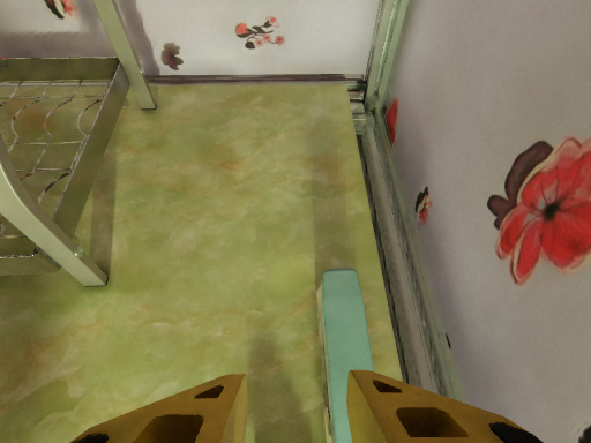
Q1. Needed: the hand-frame displacement taking the fingertips to the spot at <457, 115>. Use inches.
A1. 6.4 inches right, then 2.5 inches up, then 10.3 inches forward

Q2. closer to the fingers: the spot at <221, 370> or the spot at <293, 196>
A2. The spot at <221, 370>

Q3. Does the end effector need a leftward or rightward shift to align with the silver dish rack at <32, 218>?
A3. Left

Q4. how far till the fingertips are even with the silver dish rack
Use inches.
A4. 6.0 inches

